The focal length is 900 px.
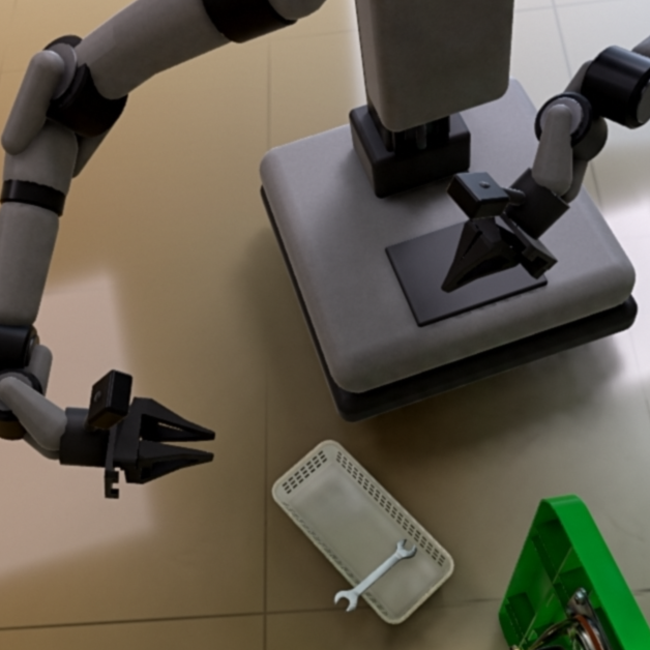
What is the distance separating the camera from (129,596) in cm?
134.4

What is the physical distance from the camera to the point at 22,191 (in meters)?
0.904

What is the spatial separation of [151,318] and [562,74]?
36.57 inches

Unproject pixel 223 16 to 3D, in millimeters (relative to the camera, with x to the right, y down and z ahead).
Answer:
(-92, -280, 816)

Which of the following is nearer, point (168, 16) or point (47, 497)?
point (168, 16)

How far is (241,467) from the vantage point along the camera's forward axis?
1.429 m

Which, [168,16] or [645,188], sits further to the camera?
[645,188]

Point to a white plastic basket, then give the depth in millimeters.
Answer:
(334, 502), 1378 millimeters

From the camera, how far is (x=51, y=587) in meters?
1.367

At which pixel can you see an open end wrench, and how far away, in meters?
[374,577], 1.268 meters

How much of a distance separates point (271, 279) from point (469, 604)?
2.146ft

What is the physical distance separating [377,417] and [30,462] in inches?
22.62

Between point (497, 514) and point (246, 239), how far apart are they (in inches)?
26.64

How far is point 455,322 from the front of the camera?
1288mm

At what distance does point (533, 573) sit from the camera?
43.00 inches

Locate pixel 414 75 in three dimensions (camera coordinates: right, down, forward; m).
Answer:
(0.105, -0.293, 1.055)

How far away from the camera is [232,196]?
5.635ft

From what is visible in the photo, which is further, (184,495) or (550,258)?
(184,495)

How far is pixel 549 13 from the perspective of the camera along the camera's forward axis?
1861mm
